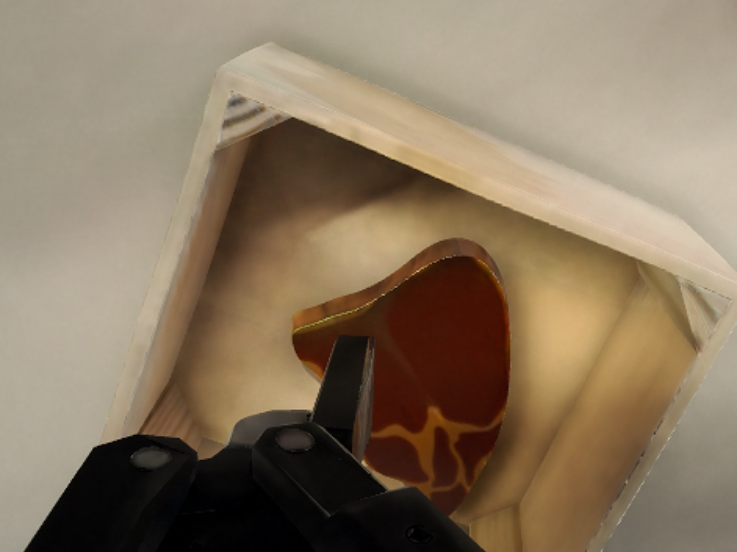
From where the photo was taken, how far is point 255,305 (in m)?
0.260

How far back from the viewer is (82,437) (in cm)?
28.7

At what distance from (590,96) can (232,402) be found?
149 millimetres

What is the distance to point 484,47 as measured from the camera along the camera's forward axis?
23.2 cm

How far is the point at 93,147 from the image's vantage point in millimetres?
252

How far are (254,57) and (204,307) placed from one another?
3.52 inches

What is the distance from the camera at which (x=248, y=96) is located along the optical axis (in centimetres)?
17.9

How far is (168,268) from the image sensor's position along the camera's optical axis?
194 mm

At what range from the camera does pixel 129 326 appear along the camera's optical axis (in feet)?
0.891

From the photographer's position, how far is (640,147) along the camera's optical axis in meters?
0.238

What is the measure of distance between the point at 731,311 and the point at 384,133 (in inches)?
3.63

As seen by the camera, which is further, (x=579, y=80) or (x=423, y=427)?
(x=423, y=427)

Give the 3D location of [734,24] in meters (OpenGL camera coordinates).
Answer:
(0.104, 0.072, -0.224)

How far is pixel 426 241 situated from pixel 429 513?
160 millimetres

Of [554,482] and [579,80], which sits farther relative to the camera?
[554,482]

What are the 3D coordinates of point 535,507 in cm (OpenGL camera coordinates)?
(5.5, -7.5, -26.3)

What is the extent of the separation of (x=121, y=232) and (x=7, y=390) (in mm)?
70

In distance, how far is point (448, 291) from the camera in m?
0.240

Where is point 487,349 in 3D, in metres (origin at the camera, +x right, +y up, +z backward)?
(0.036, -0.022, -0.246)
